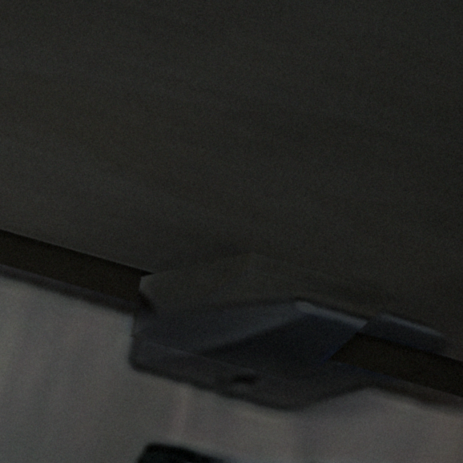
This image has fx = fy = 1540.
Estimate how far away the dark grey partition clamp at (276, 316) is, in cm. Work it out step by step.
True size: about 5.6 cm
Edges: (141, 280), (351, 337)
Apparent size = sqrt((351 - 141)^2 + (337 - 280)^2) = 218 px
Depth = focal length * true size / apparent size = 1540 * 5.6 / 218 = 39.6 cm
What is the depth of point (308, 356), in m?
0.39
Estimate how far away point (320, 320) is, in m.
0.37
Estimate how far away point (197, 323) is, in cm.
37.7
